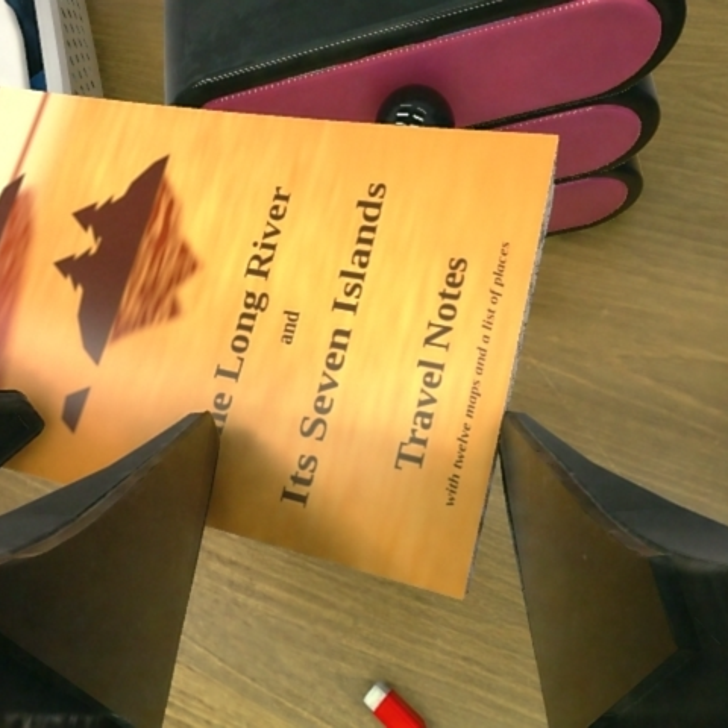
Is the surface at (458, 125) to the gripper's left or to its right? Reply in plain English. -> My answer: right.
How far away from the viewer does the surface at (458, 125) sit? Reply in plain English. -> The surface at (458, 125) sits about 10.5 in away.
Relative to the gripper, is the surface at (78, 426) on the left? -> yes
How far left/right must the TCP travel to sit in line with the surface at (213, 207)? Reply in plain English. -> About 1.5 in to the left, I think.
